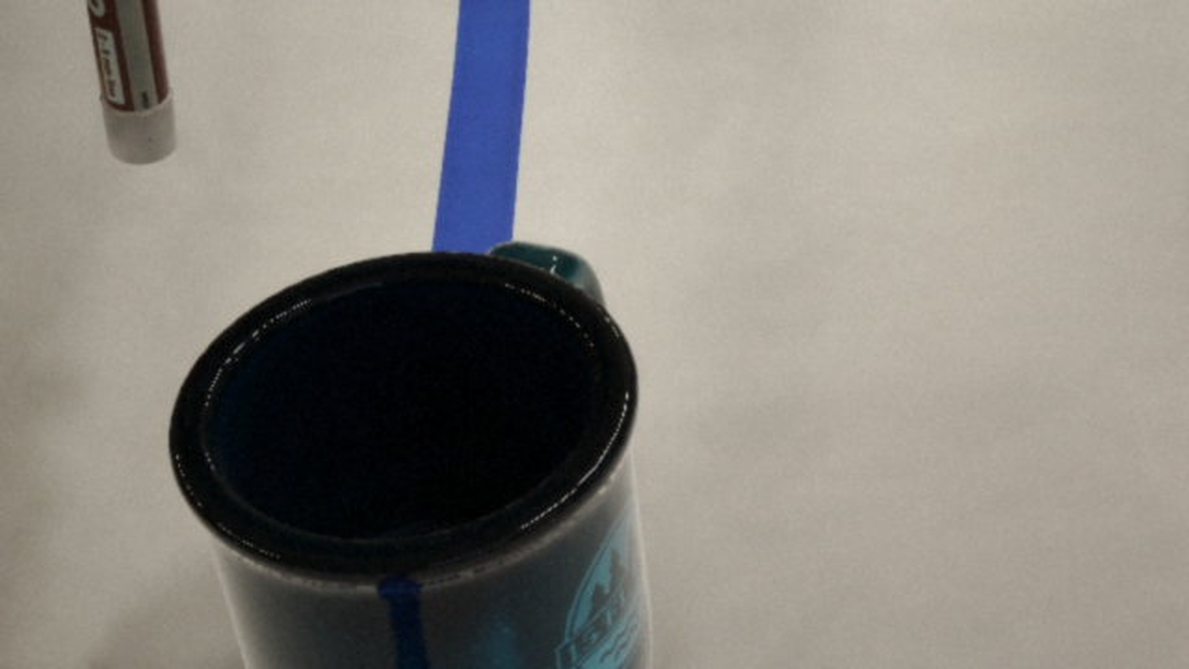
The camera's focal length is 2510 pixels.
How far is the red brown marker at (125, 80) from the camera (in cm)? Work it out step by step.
Physical span: about 1.7 cm
Opposite edges: (100, 84), (168, 74)
Apparent span = sqrt((168 - 100)^2 + (84 - 74)^2) = 69 px
Depth = focal length * physical span / apparent span = 2510 * 1.7 / 69 = 61.8 cm
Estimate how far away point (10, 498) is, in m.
0.676
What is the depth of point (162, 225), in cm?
76.2
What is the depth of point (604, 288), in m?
0.718
